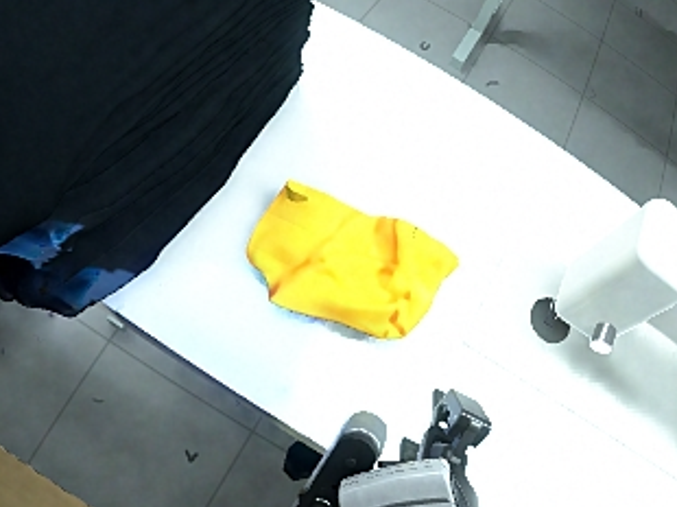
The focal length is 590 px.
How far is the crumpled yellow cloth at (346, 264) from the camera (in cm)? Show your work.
True size ~ 21.1 cm
Edge pixels: (253, 232), (434, 296)
Apparent size = sqrt((434 - 253)**2 + (296 - 232)**2) = 192 px
Depth = focal length * true size / apparent size = 590 * 21.1 / 192 = 64.8 cm
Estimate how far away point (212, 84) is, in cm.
55.0
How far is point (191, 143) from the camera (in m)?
0.553
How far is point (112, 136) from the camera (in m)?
0.424
